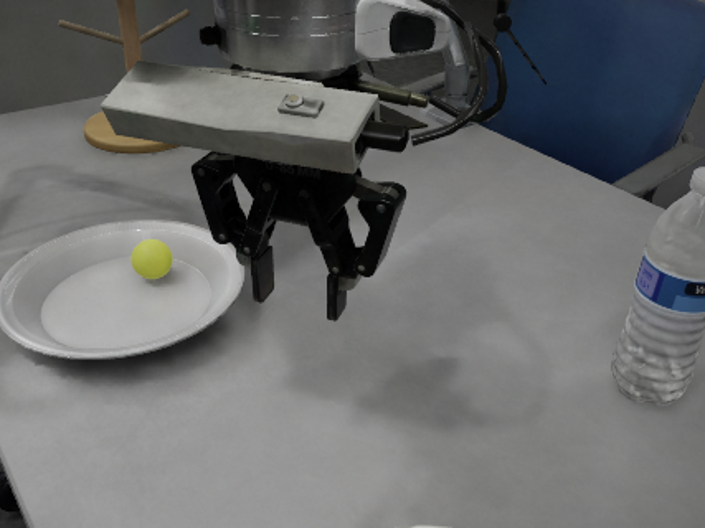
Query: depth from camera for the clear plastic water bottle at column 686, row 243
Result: ~50.7 cm.
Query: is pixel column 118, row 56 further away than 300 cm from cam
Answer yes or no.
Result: No.
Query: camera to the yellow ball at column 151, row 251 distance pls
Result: ~70.4 cm.
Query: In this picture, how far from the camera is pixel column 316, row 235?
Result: ~45.5 cm.
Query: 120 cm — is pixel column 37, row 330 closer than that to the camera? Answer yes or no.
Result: Yes.
